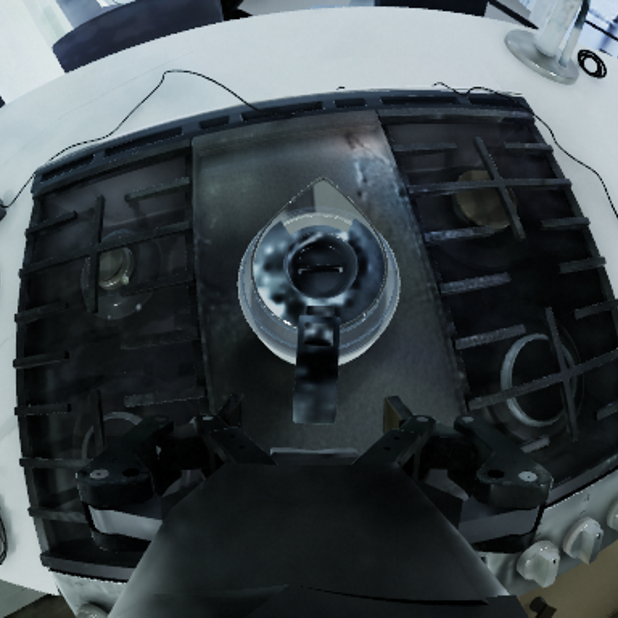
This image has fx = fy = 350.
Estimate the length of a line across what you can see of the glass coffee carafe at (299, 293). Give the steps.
True span ≈ 11.4 cm
Edges: (241, 262), (378, 336)
Span in pixels = sqrt((378 - 241)^2 + (336 - 262)^2) = 156 px
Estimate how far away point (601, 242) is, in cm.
38.4
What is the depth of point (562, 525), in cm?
28.4
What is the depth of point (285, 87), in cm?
45.3
